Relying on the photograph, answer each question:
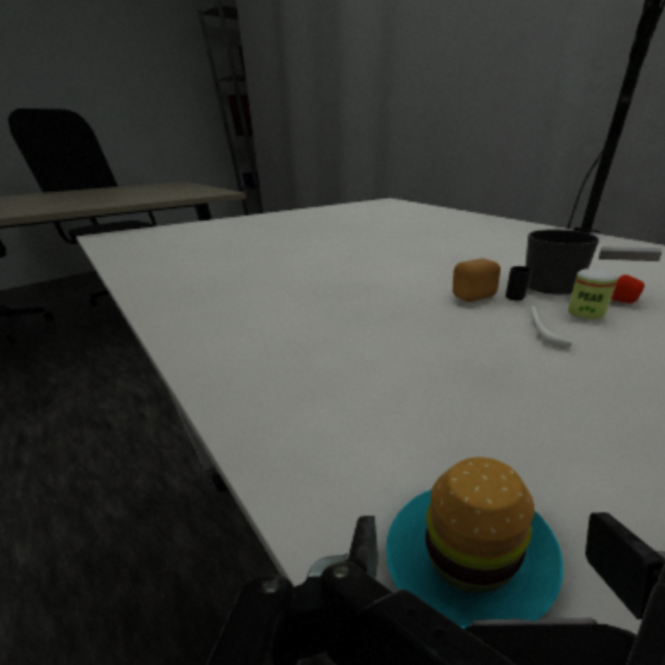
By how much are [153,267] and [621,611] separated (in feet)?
2.80

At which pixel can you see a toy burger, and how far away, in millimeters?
(475, 494), 147 millimeters

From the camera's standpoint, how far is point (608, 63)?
55.56 inches

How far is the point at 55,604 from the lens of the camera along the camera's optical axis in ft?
3.36

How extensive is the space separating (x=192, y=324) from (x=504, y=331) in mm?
391

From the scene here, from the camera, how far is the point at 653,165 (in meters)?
1.30

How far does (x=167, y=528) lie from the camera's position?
48.16 inches

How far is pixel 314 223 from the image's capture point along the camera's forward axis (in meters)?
1.16

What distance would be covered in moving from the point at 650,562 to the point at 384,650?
86mm

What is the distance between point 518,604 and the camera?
144mm

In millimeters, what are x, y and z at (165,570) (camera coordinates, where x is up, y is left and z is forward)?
(-720, 474, 1069)

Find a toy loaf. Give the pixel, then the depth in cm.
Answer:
(472,280), 52.5 cm

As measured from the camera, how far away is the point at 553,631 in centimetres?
6.4

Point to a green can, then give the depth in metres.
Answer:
[594, 304], 0.446 metres

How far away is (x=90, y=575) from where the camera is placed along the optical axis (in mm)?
1096

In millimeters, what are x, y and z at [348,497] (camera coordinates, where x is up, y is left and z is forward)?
(-114, -13, 236)
